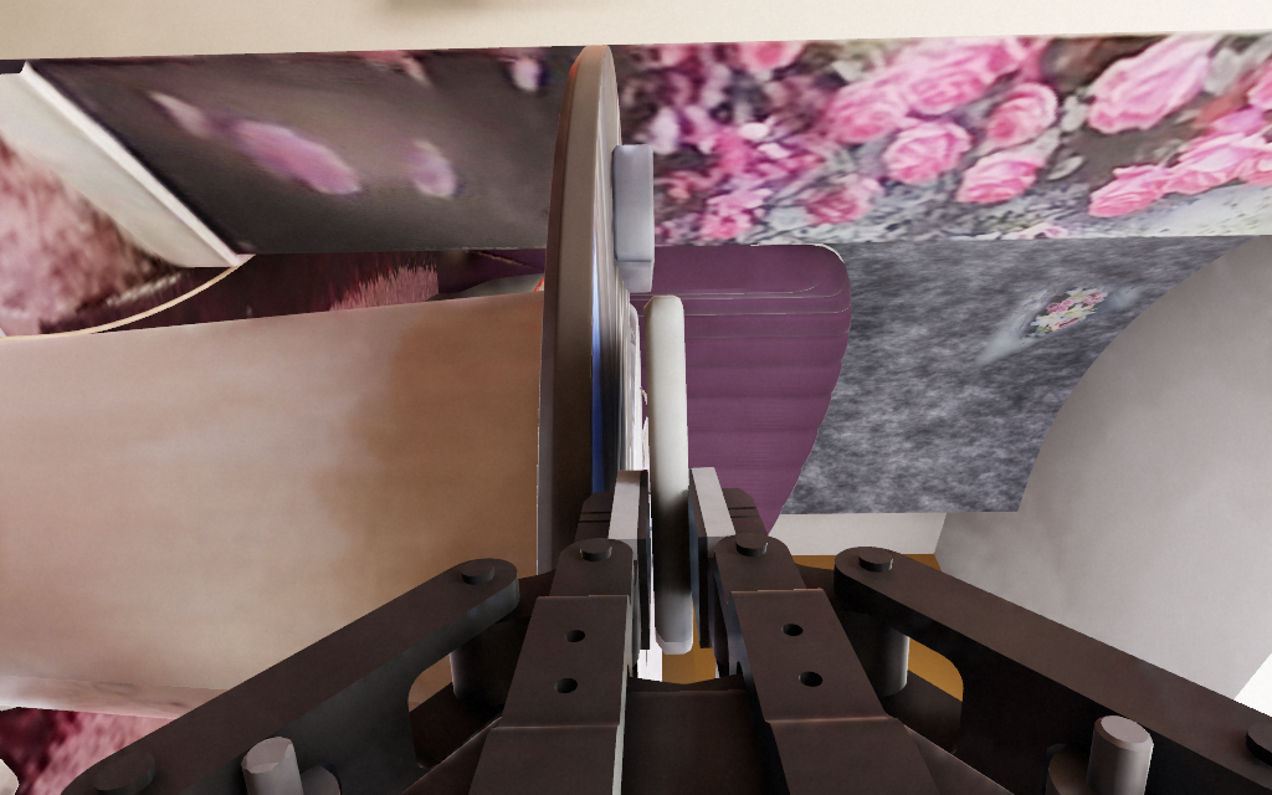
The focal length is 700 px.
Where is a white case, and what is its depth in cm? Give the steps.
Position in the image: (658, 313)
Edges: (663, 295), (674, 654)
Apparent size = sqrt((674 - 663)^2 + (654 - 295)^2) = 359 px
Real size: about 7.4 cm
Distance = focal length * real size / apparent size = 700 * 7.4 / 359 = 14.4 cm
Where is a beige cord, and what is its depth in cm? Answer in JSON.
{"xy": [150, 311], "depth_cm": 72.4}
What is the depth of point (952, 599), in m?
0.10
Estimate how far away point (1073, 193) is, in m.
0.68
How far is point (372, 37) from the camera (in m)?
0.52
